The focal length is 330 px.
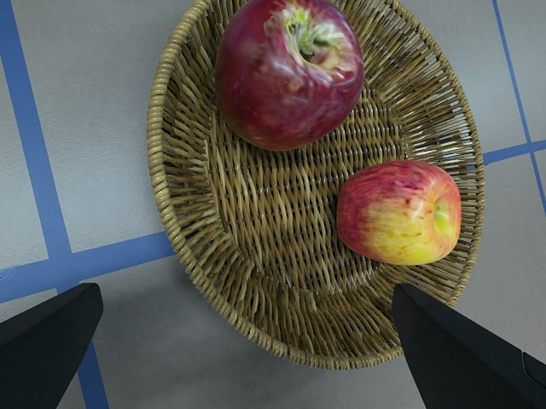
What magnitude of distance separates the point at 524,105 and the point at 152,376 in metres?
0.476

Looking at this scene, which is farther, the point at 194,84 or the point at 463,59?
the point at 463,59

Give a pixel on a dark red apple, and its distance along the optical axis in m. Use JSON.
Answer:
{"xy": [314, 73], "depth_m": 0.150}

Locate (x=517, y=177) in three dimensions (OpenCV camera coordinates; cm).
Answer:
(27.4, -3.0, 37.4)

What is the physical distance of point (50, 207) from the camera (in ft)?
0.564

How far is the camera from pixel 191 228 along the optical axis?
0.167 m

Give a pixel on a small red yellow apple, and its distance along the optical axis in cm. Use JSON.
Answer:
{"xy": [409, 225], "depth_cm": 18.0}

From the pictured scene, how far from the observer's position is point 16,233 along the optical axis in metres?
0.164

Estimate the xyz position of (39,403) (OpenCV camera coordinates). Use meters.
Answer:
(-0.053, 0.045, 0.076)

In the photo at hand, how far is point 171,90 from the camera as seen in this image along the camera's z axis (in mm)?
171

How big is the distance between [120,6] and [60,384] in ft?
0.671

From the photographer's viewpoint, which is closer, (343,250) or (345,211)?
(345,211)

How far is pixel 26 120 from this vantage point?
171mm

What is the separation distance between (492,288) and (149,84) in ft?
1.169

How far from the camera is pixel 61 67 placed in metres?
0.181

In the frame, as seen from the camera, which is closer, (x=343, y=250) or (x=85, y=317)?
(x=85, y=317)

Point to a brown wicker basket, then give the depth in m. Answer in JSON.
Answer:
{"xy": [258, 220], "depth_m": 0.218}

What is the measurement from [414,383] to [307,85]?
0.832 feet

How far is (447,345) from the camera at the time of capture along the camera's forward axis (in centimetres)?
7.1

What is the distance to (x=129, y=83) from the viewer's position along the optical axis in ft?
0.644
